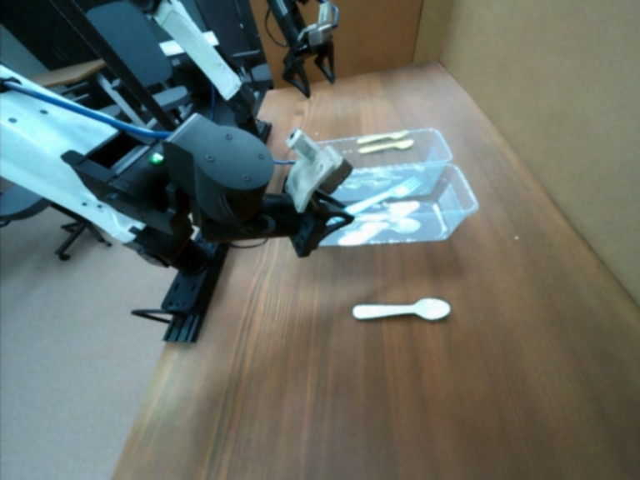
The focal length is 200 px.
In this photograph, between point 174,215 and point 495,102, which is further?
point 495,102

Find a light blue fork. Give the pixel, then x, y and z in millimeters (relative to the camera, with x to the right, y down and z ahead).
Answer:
(357, 207), at (59, -52, 313)

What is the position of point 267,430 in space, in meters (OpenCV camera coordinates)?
(-0.077, 0.283, 0.293)

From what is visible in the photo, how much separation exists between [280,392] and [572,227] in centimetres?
62.5

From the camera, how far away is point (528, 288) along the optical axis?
1.121 ft

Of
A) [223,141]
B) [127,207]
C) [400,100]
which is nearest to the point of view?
[223,141]

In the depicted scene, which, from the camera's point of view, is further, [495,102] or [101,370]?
[101,370]

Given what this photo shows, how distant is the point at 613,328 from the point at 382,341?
0.339 metres

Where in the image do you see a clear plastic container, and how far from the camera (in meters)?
[428, 144], 0.494 meters

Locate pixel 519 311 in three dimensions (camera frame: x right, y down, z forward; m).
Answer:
(0.330, 0.118, 0.326)

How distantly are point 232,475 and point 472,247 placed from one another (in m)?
0.543

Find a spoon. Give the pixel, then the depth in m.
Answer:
(435, 305), 0.344 m

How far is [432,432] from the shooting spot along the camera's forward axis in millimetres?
266

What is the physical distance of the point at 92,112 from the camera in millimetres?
154

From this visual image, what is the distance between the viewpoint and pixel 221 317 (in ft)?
1.310

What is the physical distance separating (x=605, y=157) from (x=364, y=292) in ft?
1.561

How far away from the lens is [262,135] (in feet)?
2.332

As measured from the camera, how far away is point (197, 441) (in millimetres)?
298

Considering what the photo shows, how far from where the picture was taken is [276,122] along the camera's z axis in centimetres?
82.7

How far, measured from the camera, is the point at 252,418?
0.994 feet
